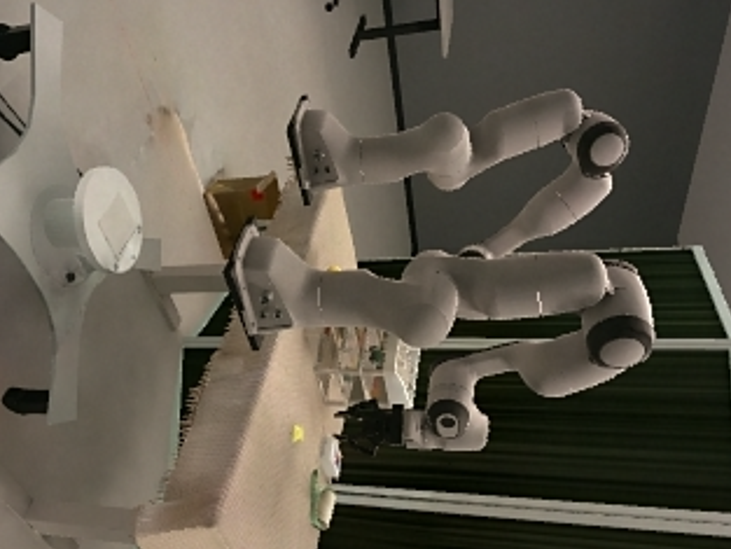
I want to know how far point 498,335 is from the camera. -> Its depth is about 2.31 m.
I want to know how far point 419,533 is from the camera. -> Its depth is about 2.02 m.
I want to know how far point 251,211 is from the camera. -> Its depth is about 2.77 m.
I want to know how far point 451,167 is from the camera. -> Its depth is about 1.58 m.
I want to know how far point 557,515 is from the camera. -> Its depth is about 2.01 m.
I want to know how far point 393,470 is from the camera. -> Its depth is about 2.18 m.
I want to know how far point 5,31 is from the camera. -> 1.58 m.
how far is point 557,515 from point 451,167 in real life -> It comes to 1.12 m.
